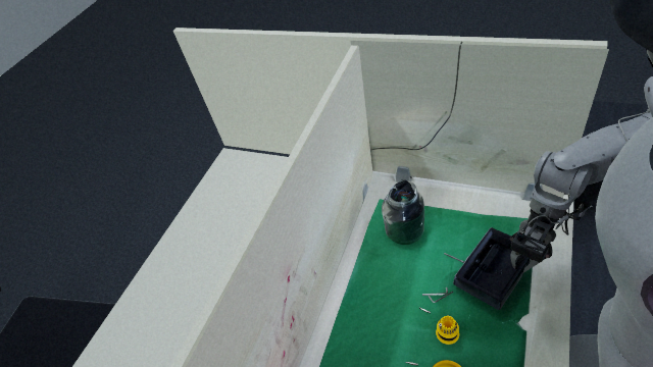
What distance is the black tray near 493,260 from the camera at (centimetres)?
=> 116cm
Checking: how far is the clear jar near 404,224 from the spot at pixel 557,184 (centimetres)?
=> 37cm
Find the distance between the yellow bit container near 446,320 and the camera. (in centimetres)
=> 105cm
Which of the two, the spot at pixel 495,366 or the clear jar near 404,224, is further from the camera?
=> the clear jar near 404,224
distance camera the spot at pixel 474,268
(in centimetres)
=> 116cm
